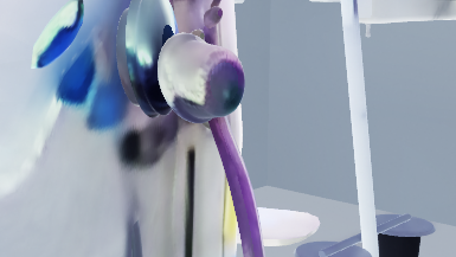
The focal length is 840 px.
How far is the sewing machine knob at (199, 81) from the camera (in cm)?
24.9
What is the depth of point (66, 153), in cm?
23.5
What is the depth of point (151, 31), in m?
0.24
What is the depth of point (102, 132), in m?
0.24
